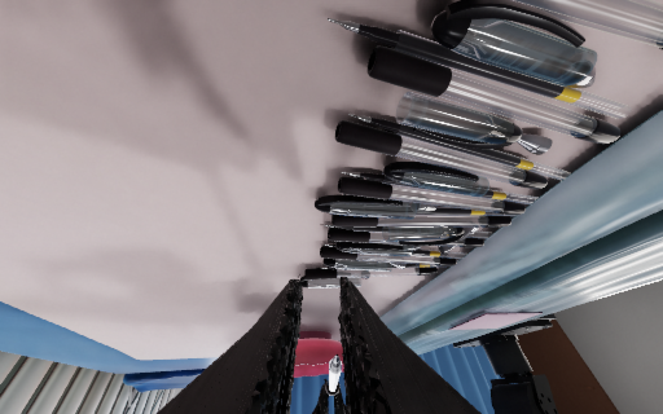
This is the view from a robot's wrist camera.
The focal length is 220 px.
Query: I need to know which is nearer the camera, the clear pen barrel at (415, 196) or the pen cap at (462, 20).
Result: The pen cap
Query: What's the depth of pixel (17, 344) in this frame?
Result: 32.3 centimeters
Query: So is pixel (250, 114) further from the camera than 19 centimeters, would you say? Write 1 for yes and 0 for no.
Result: 0
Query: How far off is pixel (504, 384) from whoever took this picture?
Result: 40.4 centimeters
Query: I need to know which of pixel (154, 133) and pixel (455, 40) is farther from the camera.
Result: Pixel (154, 133)
